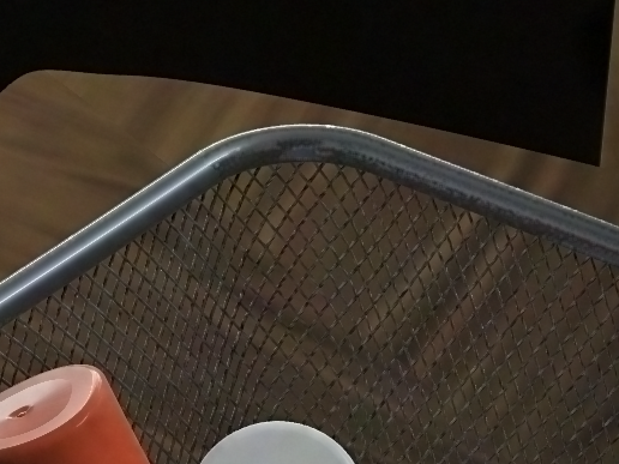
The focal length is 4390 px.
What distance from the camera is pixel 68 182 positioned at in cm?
82.4

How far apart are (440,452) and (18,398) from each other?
0.558 feet

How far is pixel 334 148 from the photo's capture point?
0.633 metres

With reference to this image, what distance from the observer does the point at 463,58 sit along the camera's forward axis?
233.3 centimetres

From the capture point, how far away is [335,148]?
2.077ft

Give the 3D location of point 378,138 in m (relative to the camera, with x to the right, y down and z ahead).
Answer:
(0.010, -0.013, 0.632)

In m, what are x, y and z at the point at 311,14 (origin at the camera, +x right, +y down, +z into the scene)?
(0.001, -0.114, 2.307)

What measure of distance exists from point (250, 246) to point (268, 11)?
1.667 metres

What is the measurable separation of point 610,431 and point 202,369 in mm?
73

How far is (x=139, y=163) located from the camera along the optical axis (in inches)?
32.63

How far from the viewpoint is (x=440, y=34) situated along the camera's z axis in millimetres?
2323

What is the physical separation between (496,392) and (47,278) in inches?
6.95

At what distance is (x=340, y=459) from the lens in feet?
1.879

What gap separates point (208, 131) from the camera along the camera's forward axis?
838 millimetres

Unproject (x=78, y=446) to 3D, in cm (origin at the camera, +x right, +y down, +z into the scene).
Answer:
(-3.0, 2.8, 57.8)

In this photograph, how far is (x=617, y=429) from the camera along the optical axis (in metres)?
0.757
